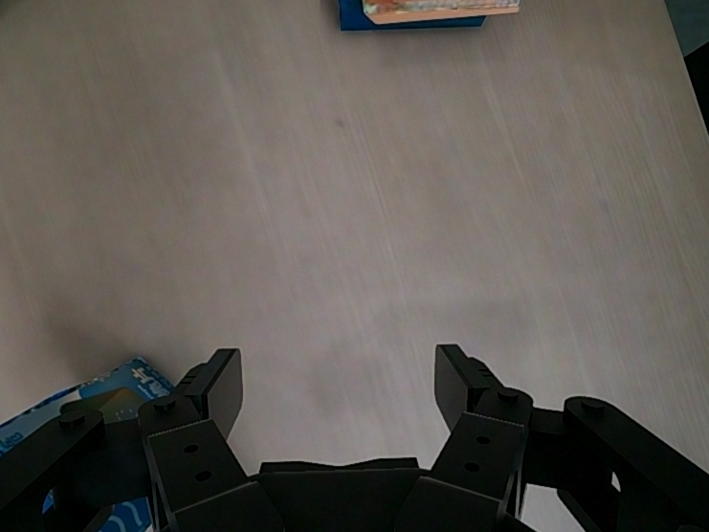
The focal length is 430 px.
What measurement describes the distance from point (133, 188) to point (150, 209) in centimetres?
2.0

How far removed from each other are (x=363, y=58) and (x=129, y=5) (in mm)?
179

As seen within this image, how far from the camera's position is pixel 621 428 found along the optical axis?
92 mm

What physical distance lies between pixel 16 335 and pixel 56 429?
0.956 ft

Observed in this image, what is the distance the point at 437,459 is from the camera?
74 millimetres

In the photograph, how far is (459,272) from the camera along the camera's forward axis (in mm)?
321

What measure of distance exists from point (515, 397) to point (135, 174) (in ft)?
1.028

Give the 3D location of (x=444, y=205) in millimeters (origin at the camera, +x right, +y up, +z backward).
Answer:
(68, 46, -322)

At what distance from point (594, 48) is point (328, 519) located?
0.378 meters

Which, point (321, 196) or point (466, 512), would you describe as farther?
point (321, 196)

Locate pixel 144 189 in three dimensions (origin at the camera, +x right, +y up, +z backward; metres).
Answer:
(-0.157, 0.057, -0.321)

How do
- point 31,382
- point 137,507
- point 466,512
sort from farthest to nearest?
point 31,382 > point 137,507 > point 466,512

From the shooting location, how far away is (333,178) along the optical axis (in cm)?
32.2

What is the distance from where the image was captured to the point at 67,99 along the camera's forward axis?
32.1 cm

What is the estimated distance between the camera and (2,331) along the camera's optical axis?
1.045ft

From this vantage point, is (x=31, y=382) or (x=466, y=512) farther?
(x=31, y=382)

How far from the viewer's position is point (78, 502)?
3.73 inches

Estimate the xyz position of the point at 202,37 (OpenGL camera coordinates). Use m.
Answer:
(-0.114, 0.171, -0.323)

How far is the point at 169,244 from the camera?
1.051 ft

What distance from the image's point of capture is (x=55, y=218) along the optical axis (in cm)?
32.0

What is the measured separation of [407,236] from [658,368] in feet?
0.706

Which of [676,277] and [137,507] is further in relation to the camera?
[676,277]

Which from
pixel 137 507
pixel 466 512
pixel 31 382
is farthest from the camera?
pixel 31 382
